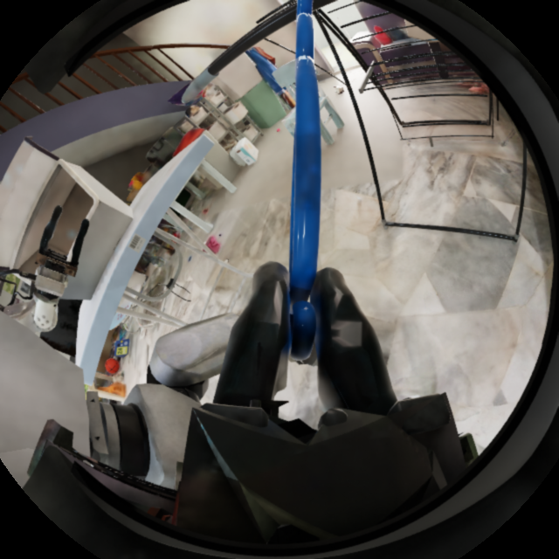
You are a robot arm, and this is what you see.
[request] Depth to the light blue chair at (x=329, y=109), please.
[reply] About 1333 mm.
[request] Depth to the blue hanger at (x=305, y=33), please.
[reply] About 56 mm.
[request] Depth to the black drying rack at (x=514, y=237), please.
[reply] About 499 mm.
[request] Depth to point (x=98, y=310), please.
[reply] About 423 mm.
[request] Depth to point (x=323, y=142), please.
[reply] About 1496 mm.
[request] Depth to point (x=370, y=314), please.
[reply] About 804 mm.
